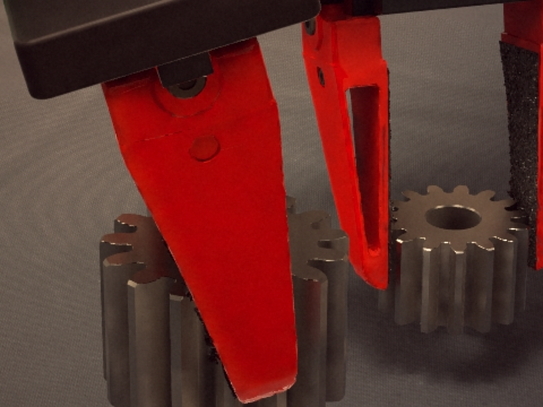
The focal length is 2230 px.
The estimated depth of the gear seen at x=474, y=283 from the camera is 599 mm.
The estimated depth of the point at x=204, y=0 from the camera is 365 mm.
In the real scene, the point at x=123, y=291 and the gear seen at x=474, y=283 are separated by 181 mm, point to point.
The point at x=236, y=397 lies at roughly 430 mm from the camera.
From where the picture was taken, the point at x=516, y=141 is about 613 mm away.
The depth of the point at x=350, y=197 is 591 mm.
